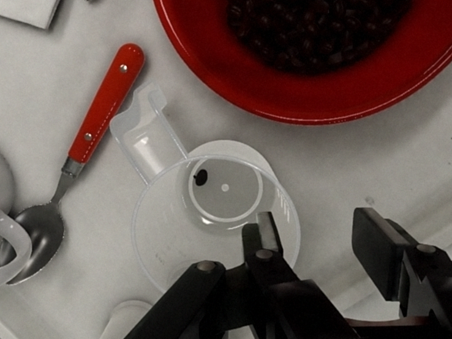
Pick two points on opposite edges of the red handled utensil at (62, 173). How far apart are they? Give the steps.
Actual span: about 18.7 cm
Edges: (12, 285), (122, 45)
Span in the image = sqrt((122 - 12)^2 + (285 - 45)^2) = 264 px
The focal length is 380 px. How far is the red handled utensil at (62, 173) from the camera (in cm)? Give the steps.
Depth = focal length * actual span / span in the image = 380 * 18.7 / 264 = 26.9 cm
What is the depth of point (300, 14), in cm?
21.1
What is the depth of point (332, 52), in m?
0.222
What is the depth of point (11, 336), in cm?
28.3
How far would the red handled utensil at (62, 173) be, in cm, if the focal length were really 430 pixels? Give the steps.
Depth = focal length * actual span / span in the image = 430 * 18.7 / 264 = 30.5 cm
